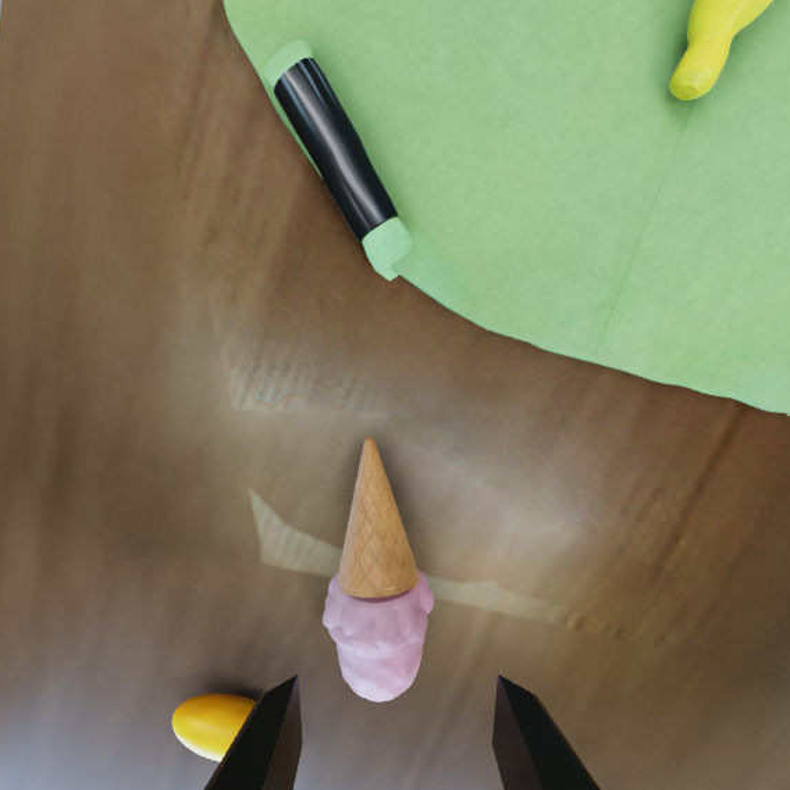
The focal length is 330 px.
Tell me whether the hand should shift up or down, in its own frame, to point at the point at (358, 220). up
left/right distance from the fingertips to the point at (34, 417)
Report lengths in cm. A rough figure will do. left 14
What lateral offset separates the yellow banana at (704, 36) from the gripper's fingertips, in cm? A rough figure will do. right 9
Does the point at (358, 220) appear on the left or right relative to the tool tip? left
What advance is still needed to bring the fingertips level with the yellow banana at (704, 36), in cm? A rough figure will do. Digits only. 4
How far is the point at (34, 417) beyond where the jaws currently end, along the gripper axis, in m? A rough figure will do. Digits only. 0.05
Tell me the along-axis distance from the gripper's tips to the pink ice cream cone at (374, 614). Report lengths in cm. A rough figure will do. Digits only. 2
